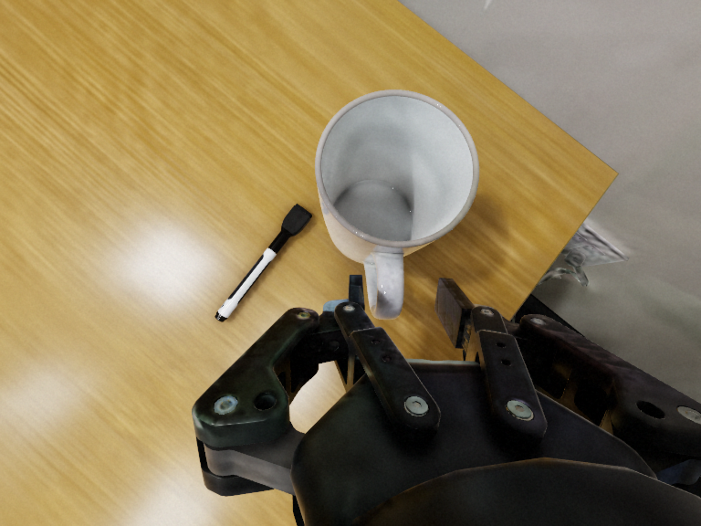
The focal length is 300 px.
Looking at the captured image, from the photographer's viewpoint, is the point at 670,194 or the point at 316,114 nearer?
the point at 316,114

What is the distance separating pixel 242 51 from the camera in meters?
0.30

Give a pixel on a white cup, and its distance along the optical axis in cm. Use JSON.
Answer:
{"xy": [378, 150], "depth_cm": 22.7}

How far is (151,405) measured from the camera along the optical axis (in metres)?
0.26

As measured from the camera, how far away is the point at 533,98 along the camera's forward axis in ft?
1.50

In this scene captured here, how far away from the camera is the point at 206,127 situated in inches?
11.27

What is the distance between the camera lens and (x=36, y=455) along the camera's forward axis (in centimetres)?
24.7

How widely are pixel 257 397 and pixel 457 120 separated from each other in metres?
0.17

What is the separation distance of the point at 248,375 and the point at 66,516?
30.7 centimetres

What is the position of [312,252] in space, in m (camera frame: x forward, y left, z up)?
(0.276, 0.035, 0.010)

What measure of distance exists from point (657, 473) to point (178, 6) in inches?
17.88

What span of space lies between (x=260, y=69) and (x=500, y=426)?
1.126 ft

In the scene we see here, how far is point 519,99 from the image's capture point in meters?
0.30

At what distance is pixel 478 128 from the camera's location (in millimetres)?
297

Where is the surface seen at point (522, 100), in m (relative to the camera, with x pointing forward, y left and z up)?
(0.303, -0.173, 0.163)

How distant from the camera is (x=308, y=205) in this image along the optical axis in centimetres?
28.1

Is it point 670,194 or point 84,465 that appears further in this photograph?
point 670,194

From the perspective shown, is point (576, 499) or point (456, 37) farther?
point (456, 37)

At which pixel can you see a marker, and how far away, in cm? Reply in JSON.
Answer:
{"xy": [225, 309], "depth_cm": 25.6}
